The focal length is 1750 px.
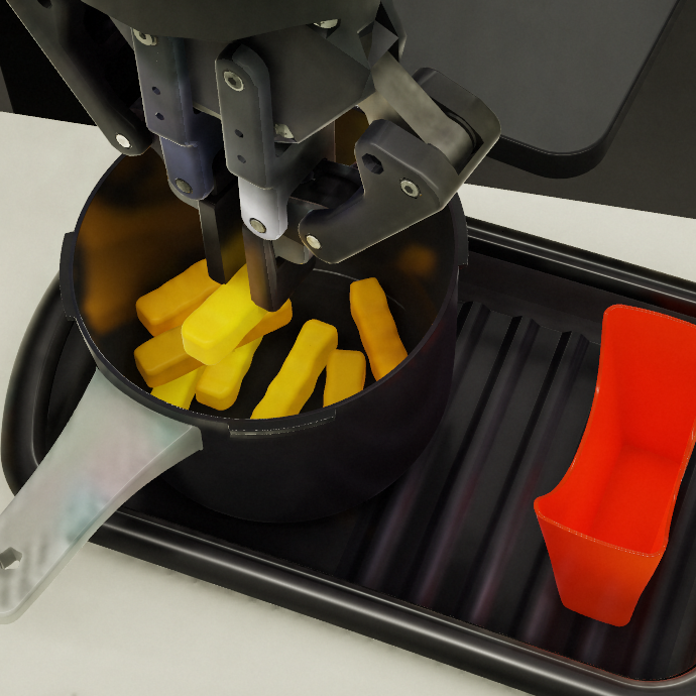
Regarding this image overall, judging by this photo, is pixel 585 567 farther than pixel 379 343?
No

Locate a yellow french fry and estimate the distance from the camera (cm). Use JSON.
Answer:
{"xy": [227, 313], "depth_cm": 46.6}

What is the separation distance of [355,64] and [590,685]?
206 mm

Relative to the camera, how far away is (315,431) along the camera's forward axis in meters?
0.48

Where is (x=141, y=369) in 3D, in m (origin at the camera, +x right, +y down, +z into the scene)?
(-0.065, 0.007, 0.553)

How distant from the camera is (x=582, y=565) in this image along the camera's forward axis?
0.49 meters

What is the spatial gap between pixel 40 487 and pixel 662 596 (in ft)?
0.63

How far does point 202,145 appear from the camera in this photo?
1.394 ft

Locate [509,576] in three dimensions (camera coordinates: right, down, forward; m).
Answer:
(0.050, 0.070, 0.538)

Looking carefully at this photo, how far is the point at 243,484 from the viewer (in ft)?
1.69

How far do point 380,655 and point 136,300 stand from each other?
0.457 ft

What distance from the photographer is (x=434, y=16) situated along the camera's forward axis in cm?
67.4

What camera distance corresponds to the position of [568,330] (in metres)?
0.59

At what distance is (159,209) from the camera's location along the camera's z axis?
1.806 ft

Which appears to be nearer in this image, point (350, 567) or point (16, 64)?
point (350, 567)

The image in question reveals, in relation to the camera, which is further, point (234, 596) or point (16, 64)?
point (16, 64)

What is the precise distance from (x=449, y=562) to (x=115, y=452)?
119 millimetres

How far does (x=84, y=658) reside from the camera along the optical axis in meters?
0.53
